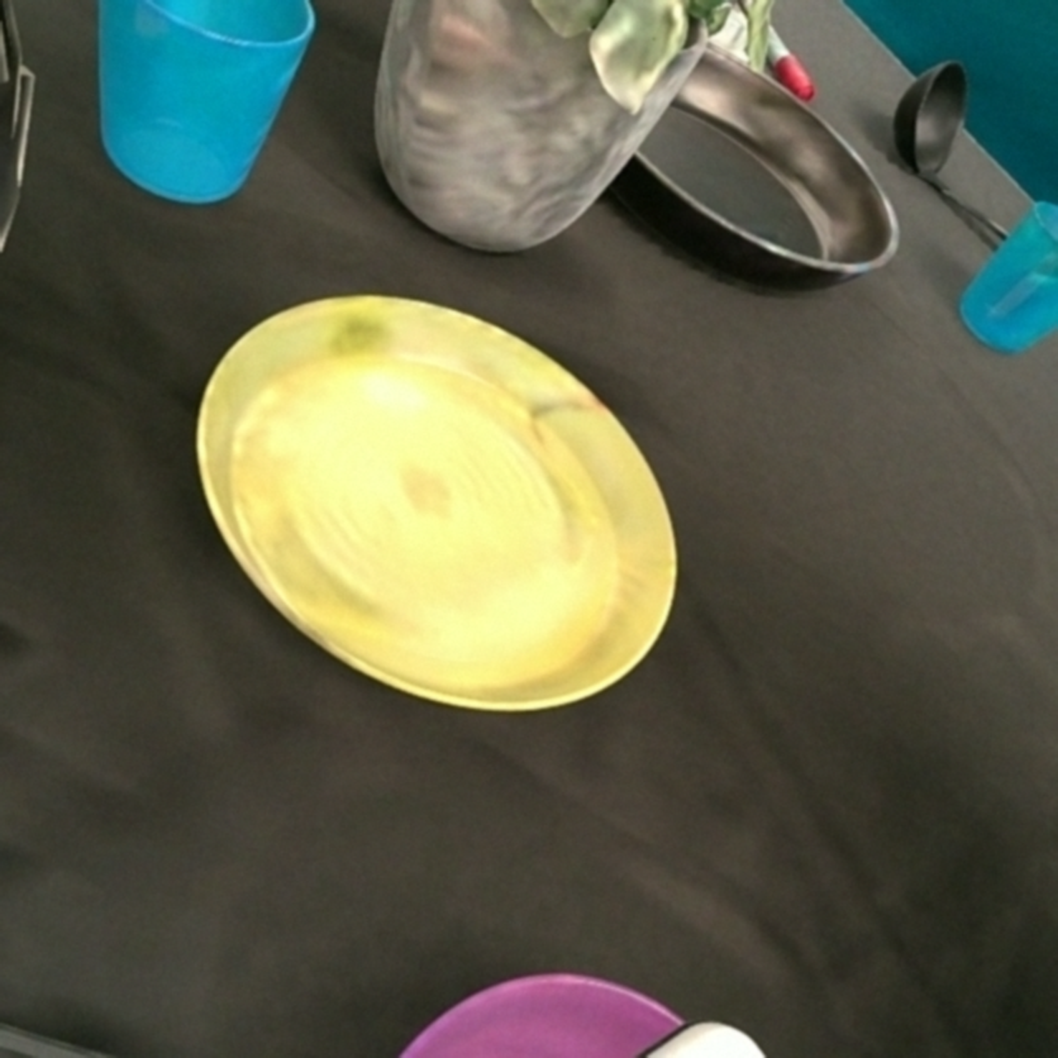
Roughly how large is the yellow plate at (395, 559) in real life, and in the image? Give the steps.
True span: about 18.3 cm
Opposite edges: (206, 388), (665, 617)
Apparent span = sqrt((665 - 206)^2 + (617 - 388)^2) = 513 px
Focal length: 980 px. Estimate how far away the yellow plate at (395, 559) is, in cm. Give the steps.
Depth = focal length * true span / apparent span = 980 * 18.3 / 513 = 35.0 cm
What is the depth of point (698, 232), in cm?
53.8
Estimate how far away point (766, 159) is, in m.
0.697
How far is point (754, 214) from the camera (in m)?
0.637
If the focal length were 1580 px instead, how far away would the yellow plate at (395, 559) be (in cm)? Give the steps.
Depth = focal length * true span / apparent span = 1580 * 18.3 / 513 = 56.4 cm
